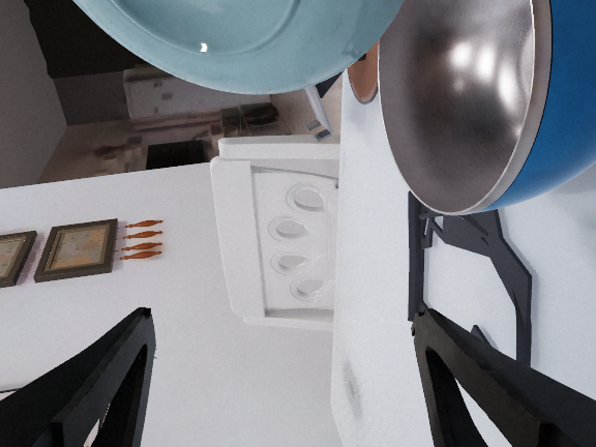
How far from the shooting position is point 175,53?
8.92 inches

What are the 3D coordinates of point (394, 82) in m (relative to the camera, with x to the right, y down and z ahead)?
(0.052, -0.077, 0.256)

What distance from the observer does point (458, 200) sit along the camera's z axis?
8.70 inches

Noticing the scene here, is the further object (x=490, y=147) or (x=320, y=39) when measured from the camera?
(x=490, y=147)

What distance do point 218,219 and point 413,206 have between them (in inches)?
17.21

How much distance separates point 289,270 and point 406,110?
0.569m

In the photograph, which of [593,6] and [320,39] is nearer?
[593,6]

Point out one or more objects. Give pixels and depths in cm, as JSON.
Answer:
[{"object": "white chair", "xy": [248, 254], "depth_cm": 77.4}]

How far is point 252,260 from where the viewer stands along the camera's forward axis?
78.2cm

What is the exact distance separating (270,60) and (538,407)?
0.177 metres

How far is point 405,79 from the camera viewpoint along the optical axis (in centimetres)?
25.6

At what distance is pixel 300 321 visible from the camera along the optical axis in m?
0.851

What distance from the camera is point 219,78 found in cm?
23.7

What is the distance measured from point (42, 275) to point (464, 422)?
1.299 metres

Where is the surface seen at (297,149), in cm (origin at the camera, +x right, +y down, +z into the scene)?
(-0.2, -10.6, 66.0)

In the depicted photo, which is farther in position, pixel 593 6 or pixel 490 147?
pixel 490 147

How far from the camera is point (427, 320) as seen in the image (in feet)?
0.479

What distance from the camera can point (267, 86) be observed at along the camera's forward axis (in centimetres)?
24.0
